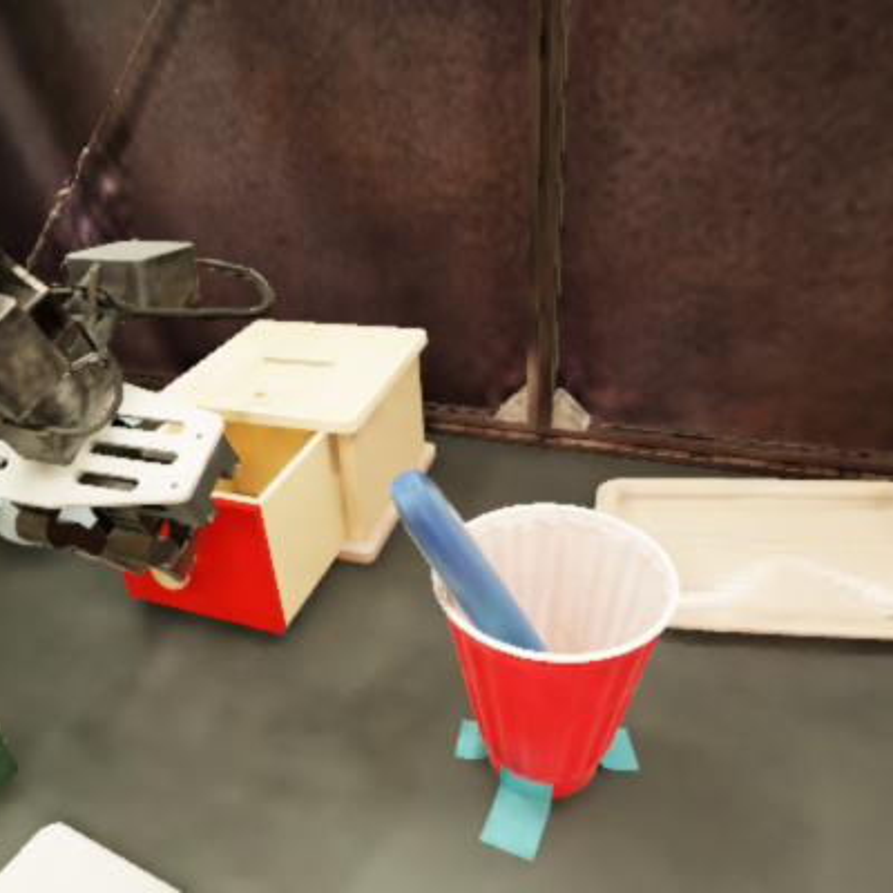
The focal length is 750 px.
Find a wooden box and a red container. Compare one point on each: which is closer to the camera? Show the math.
Wooden box: pixel (266, 387), depth ≈ 49.7 cm
Red container: pixel (557, 552), depth ≈ 35.4 cm
Comparison: 35.4 < 49.7
Answer: red container
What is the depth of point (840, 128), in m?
0.45
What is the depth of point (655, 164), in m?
0.50
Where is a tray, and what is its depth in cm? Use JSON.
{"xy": [769, 527], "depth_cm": 49.1}
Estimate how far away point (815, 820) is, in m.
0.32
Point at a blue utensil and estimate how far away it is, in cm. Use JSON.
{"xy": [427, 510], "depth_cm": 28.9}
